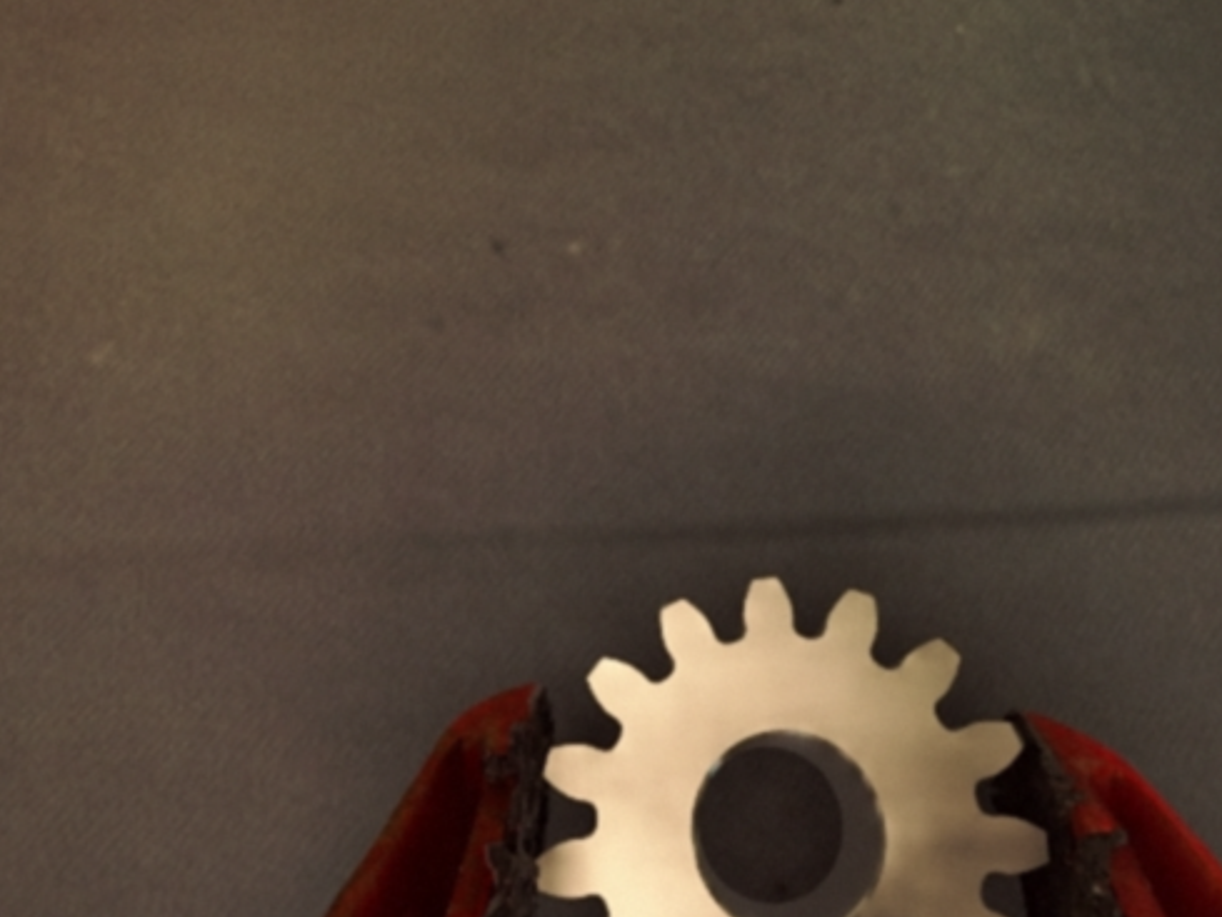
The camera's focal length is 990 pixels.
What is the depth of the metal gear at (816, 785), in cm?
8.3
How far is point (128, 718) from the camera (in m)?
0.124
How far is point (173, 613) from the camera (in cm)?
12.8
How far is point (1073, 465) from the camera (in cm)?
13.8
